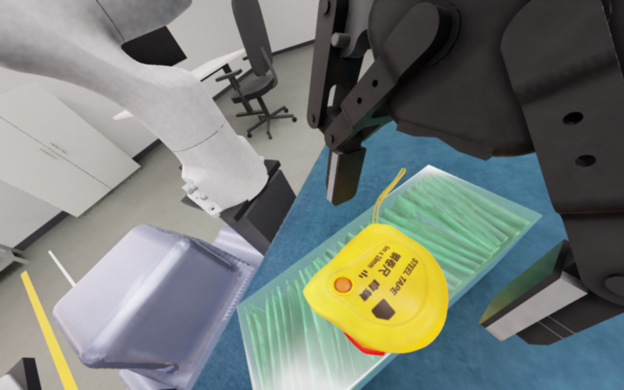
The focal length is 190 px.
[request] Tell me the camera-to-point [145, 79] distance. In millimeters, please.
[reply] 246 mm
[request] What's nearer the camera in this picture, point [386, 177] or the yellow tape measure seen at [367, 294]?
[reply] the yellow tape measure seen at [367, 294]
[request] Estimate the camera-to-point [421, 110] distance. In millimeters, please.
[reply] 66 mm
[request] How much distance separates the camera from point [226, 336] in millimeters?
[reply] 248 mm
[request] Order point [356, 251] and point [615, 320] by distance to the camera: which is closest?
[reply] point [356, 251]
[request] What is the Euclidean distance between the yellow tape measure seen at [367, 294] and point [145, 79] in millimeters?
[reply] 345 mm
